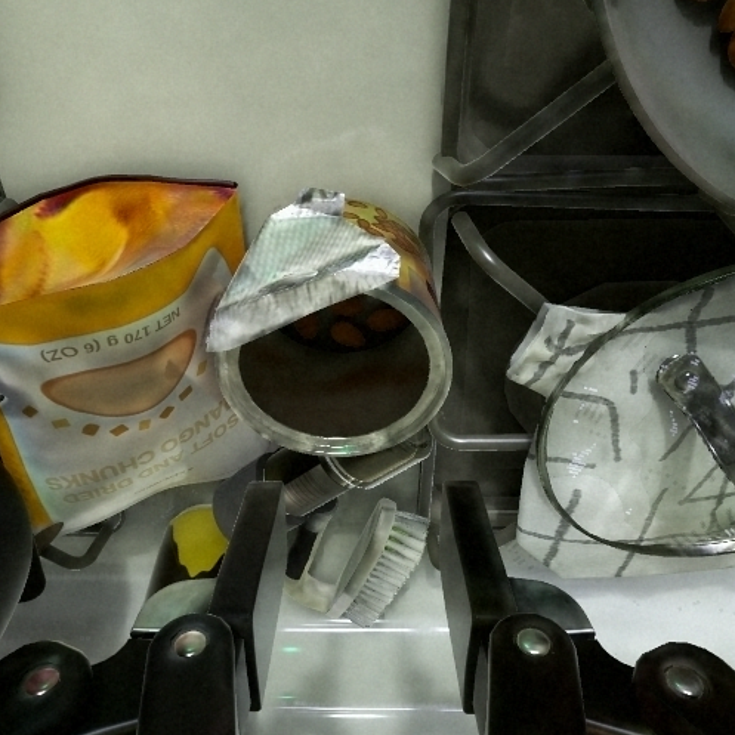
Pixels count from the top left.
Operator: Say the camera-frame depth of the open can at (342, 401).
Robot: 278 millimeters
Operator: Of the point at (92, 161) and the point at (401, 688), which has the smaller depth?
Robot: The point at (92, 161)
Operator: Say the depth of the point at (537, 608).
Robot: 104 millimeters
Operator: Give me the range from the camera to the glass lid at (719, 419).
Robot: 239 millimeters
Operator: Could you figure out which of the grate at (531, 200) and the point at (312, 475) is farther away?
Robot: The point at (312, 475)
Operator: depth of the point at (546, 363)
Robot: 248 millimeters
